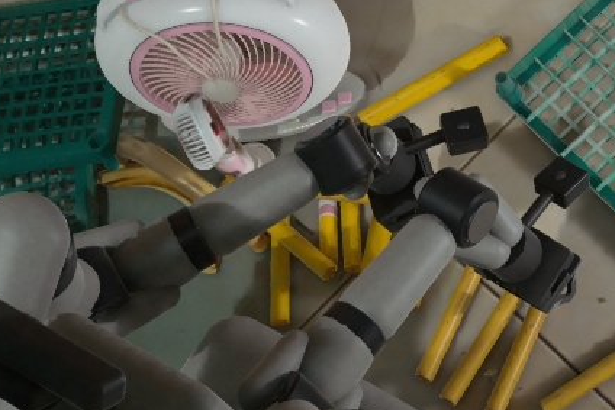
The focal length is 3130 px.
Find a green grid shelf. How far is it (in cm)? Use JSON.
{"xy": [18, 160], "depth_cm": 344.0}
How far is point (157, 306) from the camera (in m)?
3.039
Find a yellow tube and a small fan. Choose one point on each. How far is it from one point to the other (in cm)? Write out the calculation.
Yellow tube: pixel (607, 371), depth ~ 321.2 cm
Small fan: pixel (203, 134), depth ~ 332.1 cm
Difference across the image ~ 49.2 cm
Depth difference = 332.1 - 321.2 = 10.9 cm
Straight-line distance = sqrt(difference across the image**2 + depth difference**2) = sqrt(49.2**2 + 10.9**2) = 50.4 cm
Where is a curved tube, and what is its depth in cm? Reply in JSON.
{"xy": [158, 157], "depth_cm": 337.5}
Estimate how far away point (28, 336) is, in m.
2.524
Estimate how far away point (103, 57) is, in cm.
333.8
